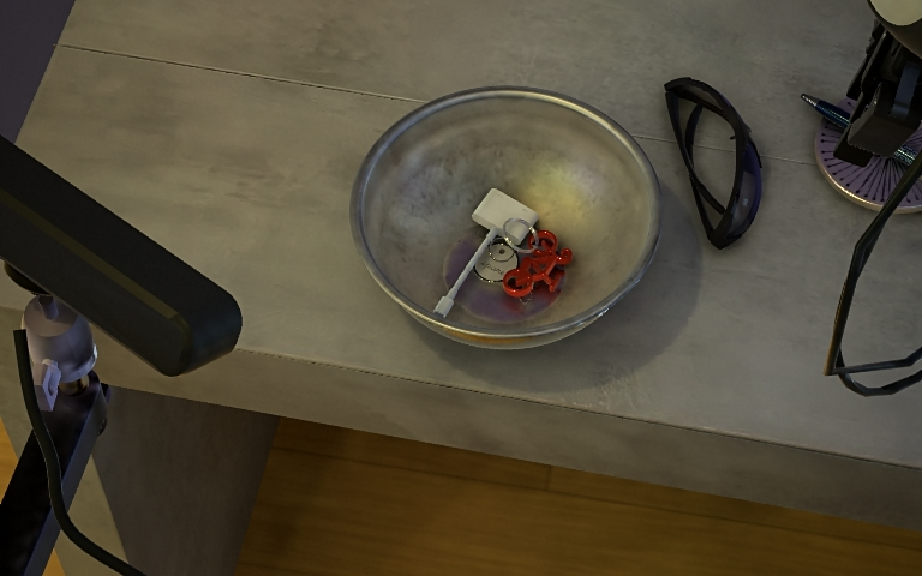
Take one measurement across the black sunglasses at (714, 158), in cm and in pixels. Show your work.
True size: about 4.9 cm
Edge pixels: (686, 167), (756, 146)
Apparent size = sqrt((756 - 686)^2 + (167 - 146)^2) = 73 px
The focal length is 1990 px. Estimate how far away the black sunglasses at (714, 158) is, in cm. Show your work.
Depth = focal length * true size / apparent size = 1990 * 4.9 / 73 = 133.6 cm
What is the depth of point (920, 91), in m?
1.148
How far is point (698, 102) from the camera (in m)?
1.398
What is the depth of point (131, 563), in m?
1.632
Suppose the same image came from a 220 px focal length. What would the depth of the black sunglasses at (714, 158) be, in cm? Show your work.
Depth = focal length * true size / apparent size = 220 * 4.9 / 73 = 14.8 cm
